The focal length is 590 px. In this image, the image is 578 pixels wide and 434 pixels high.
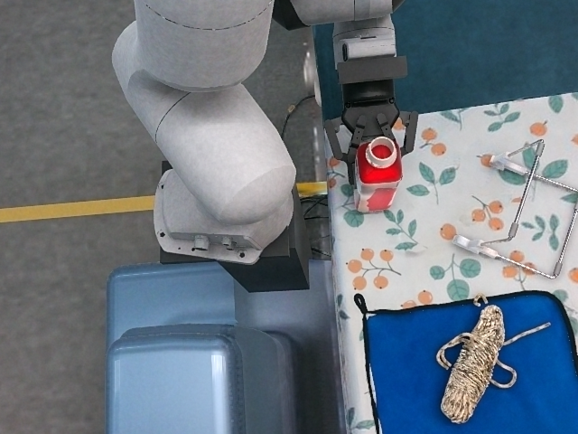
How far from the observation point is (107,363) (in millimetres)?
884

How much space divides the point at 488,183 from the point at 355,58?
0.32 meters

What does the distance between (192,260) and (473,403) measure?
45.8 cm

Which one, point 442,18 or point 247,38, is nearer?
point 247,38

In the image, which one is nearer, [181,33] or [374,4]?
[181,33]

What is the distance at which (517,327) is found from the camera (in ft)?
2.84

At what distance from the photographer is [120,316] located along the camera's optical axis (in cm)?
137.2

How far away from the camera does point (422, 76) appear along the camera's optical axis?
99.0 cm

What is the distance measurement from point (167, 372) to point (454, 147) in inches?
22.24

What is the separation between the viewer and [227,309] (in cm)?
135.4

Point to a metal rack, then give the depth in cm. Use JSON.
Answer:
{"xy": [479, 245], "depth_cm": 86.0}

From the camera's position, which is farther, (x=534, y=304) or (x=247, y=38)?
(x=534, y=304)

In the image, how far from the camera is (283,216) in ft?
2.96

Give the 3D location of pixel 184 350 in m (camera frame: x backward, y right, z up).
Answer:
(-0.871, -0.154, -0.196)

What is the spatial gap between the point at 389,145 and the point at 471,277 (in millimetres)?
263

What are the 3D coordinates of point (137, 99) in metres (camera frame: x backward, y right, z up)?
(-0.593, -0.152, 0.118)

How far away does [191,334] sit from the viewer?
89.2 centimetres

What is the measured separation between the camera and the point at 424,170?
0.94 meters

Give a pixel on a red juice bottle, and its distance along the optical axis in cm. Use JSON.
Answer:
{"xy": [372, 159], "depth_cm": 76.6}
